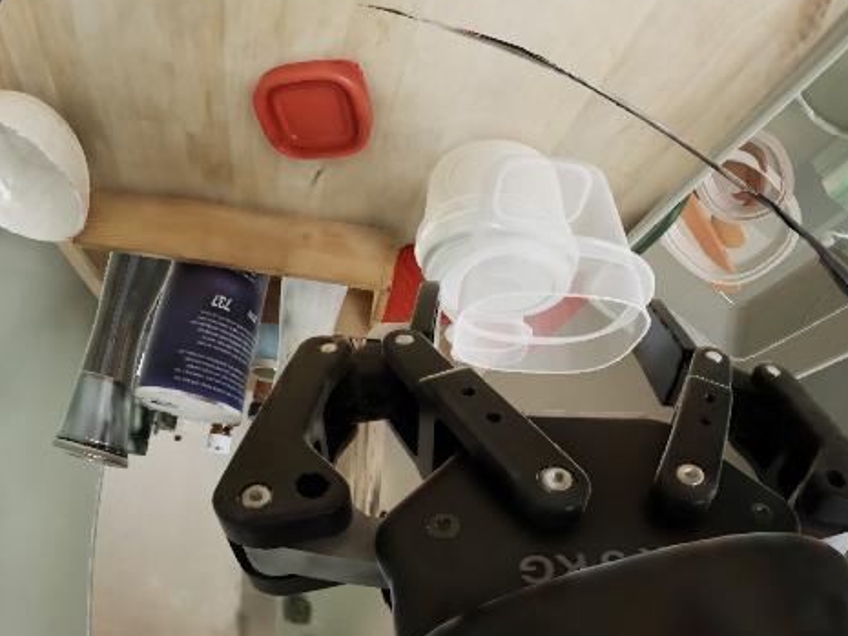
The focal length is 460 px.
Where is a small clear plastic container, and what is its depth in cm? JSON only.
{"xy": [535, 307], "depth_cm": 18.7}
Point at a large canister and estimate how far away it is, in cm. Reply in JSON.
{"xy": [185, 330], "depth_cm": 27.8}
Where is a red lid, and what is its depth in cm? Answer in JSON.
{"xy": [307, 106], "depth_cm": 23.2}
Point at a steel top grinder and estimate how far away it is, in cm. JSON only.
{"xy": [95, 432], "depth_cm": 24.7}
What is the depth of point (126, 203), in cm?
29.0
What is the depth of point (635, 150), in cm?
26.2
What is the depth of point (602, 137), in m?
0.26
